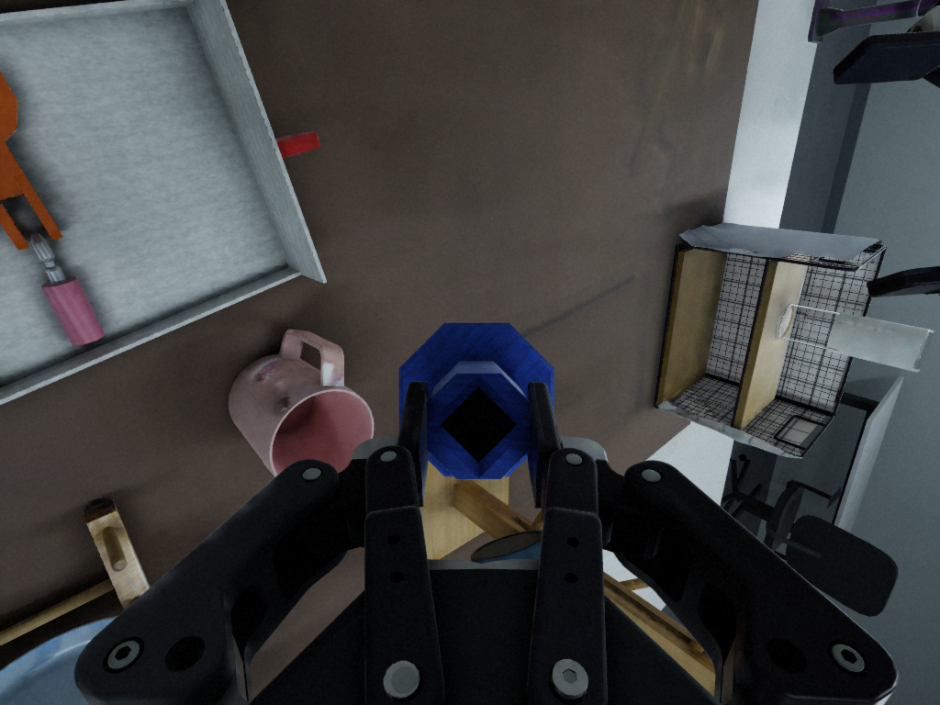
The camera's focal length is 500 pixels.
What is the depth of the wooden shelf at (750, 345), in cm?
81.4
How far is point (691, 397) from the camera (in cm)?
98.2
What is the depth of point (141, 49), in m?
0.305
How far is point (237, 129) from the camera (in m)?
0.347
